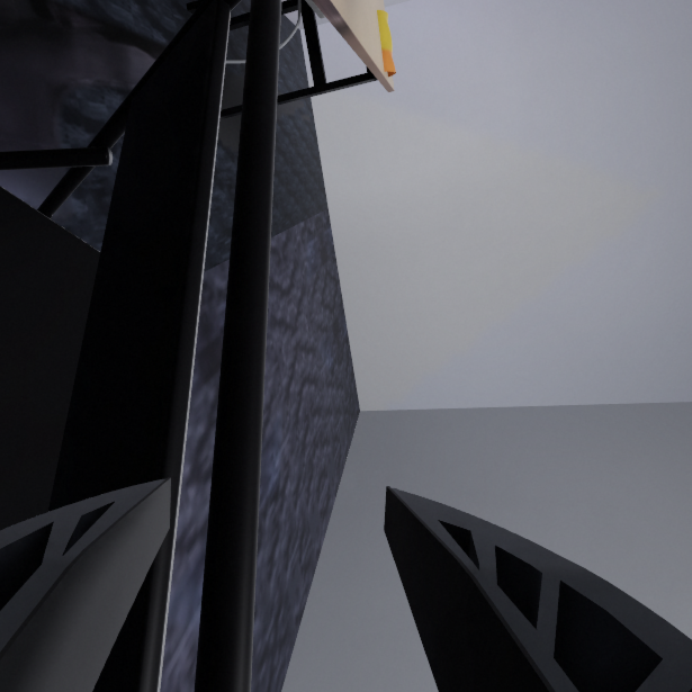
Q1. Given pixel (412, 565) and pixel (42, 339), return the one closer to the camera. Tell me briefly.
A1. Going with pixel (412, 565).

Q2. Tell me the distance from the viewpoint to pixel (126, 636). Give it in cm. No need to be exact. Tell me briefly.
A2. Roughly 19 cm from the viewpoint.

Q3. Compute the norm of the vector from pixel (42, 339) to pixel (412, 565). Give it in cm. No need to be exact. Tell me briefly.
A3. Somewhere around 50 cm.

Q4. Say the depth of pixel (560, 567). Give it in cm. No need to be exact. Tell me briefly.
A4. About 8 cm.

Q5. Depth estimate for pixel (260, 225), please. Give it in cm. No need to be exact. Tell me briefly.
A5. I'd estimate 19 cm.

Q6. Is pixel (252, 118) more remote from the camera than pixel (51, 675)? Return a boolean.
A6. true

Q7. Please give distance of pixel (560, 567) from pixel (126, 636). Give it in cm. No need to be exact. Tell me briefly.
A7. Estimated: 17 cm.

